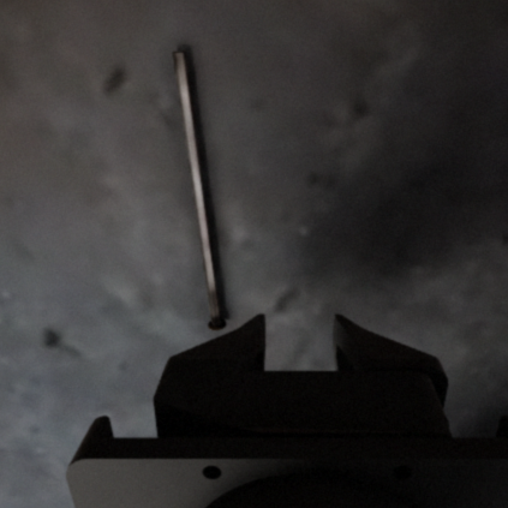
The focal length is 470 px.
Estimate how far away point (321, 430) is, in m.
0.104
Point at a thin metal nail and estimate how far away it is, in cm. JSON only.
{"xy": [213, 303], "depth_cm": 21.6}
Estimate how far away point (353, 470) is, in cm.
9.8
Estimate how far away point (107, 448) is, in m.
0.099
